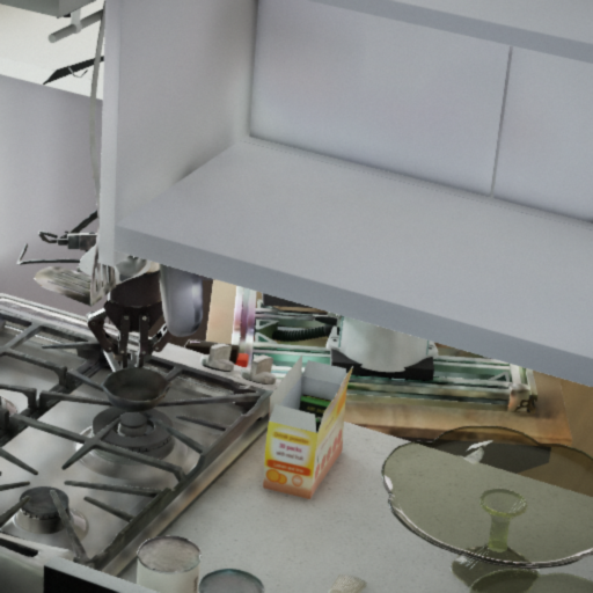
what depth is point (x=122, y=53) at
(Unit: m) 1.81 m
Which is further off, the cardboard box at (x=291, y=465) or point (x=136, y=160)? The cardboard box at (x=291, y=465)
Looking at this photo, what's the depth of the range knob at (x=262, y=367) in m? 2.70 m
